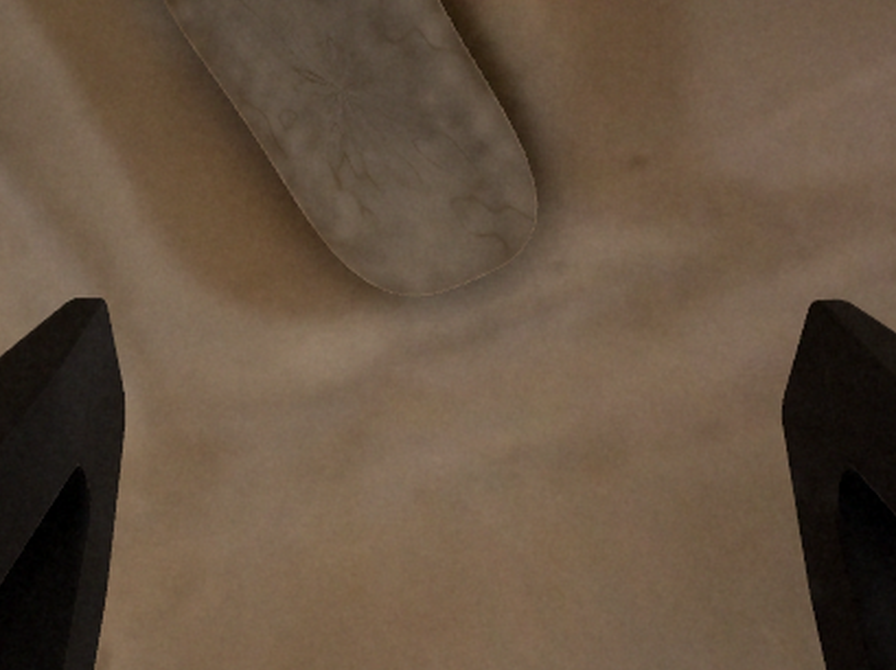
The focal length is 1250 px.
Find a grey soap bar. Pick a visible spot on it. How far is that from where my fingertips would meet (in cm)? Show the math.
Where the fingertips would meet: pixel (455, 352), depth ≈ 11.2 cm
Grey soap bar: pixel (408, 149), depth ≈ 21.6 cm
Forward = object depth - fingertip depth = 21.6 - 11.2 = 10.4 cm
Right of the fingertips ≈ -0.3 cm
Down from the fingertips ≈ -2.9 cm
Straight-line distance = sqrt(forward^2 + right^2 + down^2) = sqrt(10.4^2 + (-0.3)^2 + (-2.9)^2) = 10.8 cm
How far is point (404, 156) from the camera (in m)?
0.216
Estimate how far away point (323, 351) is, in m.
0.256
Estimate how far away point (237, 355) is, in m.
0.258
